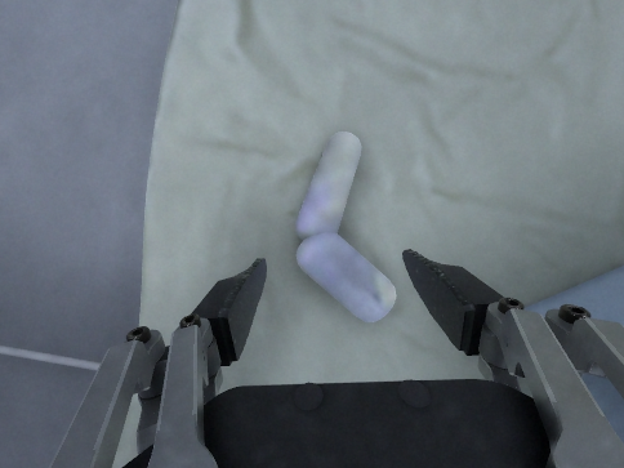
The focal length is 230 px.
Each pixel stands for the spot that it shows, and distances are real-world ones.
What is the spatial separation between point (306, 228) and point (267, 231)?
53 millimetres

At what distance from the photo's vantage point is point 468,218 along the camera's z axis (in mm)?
238

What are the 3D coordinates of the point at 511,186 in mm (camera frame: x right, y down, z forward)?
(203, -49, 237)

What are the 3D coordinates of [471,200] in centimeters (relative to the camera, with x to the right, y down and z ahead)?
(16.3, -3.5, 23.8)

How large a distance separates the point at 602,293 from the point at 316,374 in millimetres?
268

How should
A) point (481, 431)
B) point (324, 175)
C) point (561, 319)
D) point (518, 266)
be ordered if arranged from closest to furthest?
point (481, 431), point (561, 319), point (324, 175), point (518, 266)

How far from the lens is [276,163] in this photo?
0.248m

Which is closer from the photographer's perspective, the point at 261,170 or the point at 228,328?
the point at 228,328

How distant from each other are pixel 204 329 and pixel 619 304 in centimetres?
29.5

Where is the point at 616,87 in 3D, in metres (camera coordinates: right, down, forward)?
(0.308, -0.149, 0.236)

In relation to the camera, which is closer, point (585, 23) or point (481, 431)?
point (481, 431)

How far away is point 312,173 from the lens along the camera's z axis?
0.806 ft

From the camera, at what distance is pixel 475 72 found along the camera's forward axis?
0.796 feet

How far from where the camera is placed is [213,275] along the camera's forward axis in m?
0.246

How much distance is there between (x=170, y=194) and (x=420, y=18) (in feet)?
1.067

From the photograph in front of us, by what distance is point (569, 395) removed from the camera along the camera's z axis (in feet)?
0.118

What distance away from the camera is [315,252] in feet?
0.671

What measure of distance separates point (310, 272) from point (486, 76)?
0.891 feet

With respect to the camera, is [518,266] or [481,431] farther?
[518,266]

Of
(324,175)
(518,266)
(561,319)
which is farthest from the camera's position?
(518,266)

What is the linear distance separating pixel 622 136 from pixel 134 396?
570 mm

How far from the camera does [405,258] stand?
0.121 m

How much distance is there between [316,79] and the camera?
24.9 centimetres
